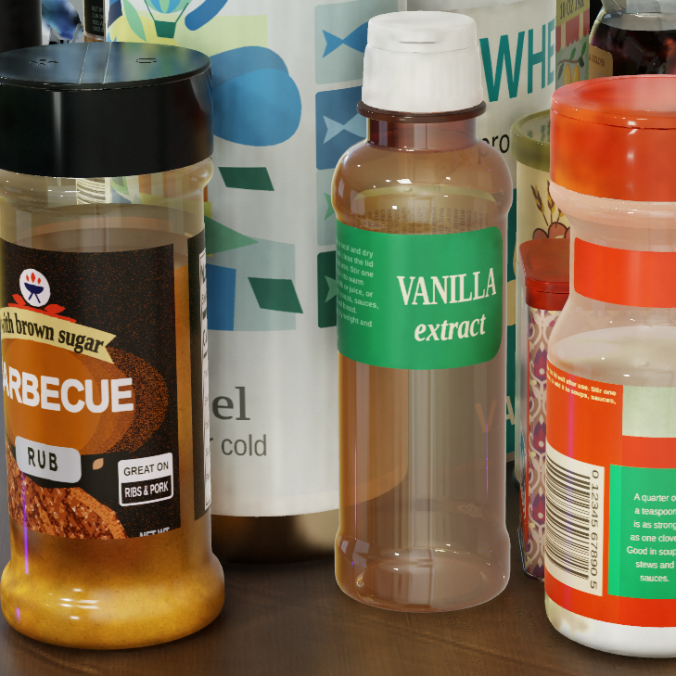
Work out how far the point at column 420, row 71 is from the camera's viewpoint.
Approximately 683 millimetres.
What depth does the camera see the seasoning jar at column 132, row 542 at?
Approximately 687 millimetres.
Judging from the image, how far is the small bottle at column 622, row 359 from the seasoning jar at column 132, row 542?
Approximately 124 millimetres.
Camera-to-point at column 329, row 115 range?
Approximately 716 millimetres.
